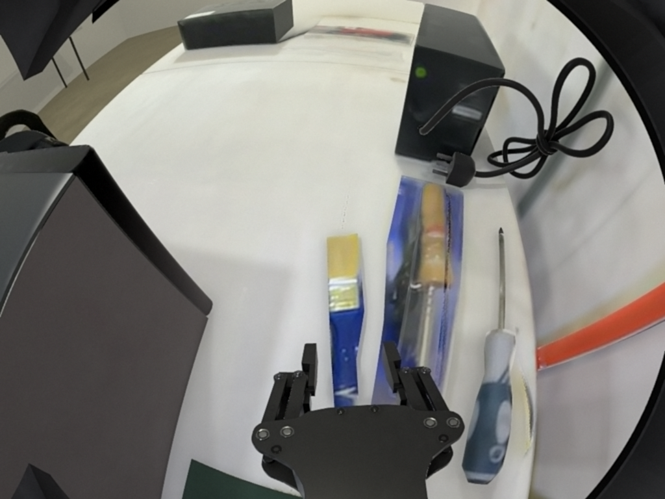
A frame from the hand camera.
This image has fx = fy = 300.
How far does the camera sit from the blue grey screwdriver at pixel [500, 359] (centimetres)? Just the number.
19.3
How far does the camera sit from pixel [179, 24] (centimetres)? Just the number.
51.7
How far does the camera sit from the black power cord at pixel [452, 102] (centimetres)? Just the number.
23.9
How far does the camera sit from pixel [154, 379] (centimetres)? Just the number.
16.0
